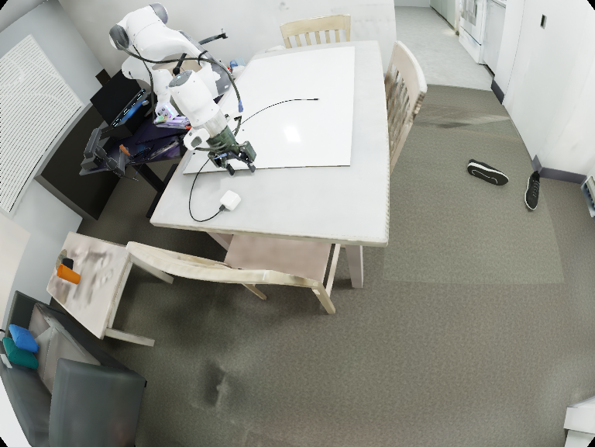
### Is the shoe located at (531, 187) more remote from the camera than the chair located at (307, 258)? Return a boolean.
true

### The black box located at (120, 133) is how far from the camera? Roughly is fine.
roughly 127 centimeters

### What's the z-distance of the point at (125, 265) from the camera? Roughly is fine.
roughly 115 centimeters

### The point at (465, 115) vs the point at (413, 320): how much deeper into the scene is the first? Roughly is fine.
roughly 57 centimeters

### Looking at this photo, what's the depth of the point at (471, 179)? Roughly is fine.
roughly 136 centimeters

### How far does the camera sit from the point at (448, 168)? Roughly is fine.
roughly 145 centimeters

